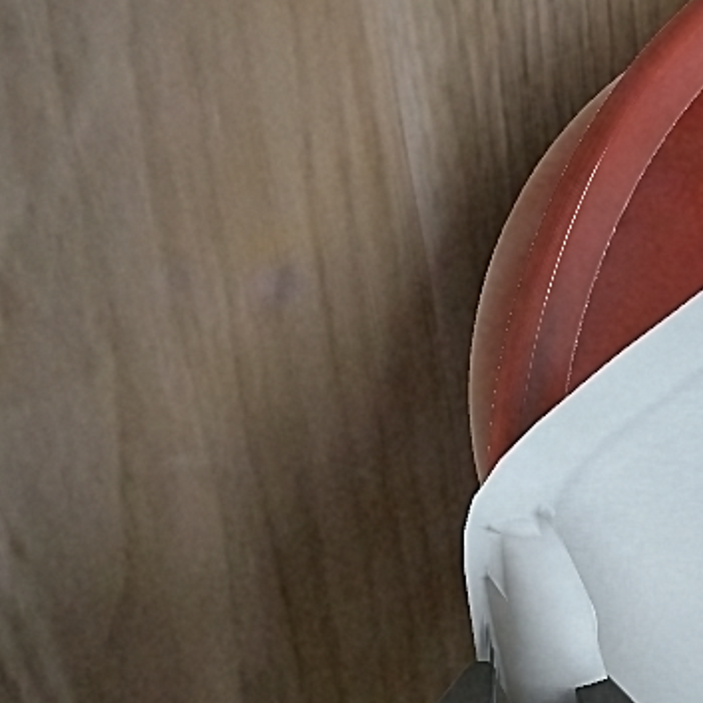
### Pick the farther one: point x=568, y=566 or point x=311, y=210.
point x=311, y=210

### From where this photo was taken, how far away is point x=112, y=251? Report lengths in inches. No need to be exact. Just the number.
8

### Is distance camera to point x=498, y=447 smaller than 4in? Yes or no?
no

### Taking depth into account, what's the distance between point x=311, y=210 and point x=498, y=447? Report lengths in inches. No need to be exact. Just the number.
2

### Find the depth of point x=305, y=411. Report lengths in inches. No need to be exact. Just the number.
9

